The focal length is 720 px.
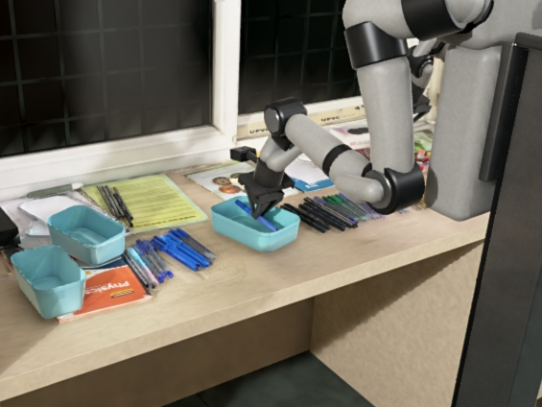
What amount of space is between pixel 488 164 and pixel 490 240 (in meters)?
0.13

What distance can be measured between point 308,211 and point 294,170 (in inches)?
9.80

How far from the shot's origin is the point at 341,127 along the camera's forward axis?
6.745ft

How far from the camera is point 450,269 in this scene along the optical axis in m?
1.78

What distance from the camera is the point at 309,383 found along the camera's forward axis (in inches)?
88.00

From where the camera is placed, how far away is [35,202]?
1.59 metres

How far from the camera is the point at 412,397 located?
2.00m

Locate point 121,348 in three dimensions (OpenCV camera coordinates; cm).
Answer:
(-24.2, 23.5, 115.2)

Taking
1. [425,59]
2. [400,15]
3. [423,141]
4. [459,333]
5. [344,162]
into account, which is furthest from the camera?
[423,141]

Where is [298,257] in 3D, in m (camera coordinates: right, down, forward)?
(0.056, 0.108, 1.435)

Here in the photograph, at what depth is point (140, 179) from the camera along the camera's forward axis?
1.75 meters

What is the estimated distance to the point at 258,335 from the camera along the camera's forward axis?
2231 mm

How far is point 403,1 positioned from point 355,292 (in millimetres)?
1236

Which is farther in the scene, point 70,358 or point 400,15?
point 70,358

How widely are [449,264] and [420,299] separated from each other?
157 millimetres

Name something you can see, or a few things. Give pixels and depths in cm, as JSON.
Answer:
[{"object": "light blue container", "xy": [48, 267], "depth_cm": 129.3}, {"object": "yellow printed sheet", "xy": [161, 210], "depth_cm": 159.8}]

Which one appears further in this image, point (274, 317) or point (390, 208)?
point (274, 317)

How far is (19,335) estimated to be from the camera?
1.15 metres
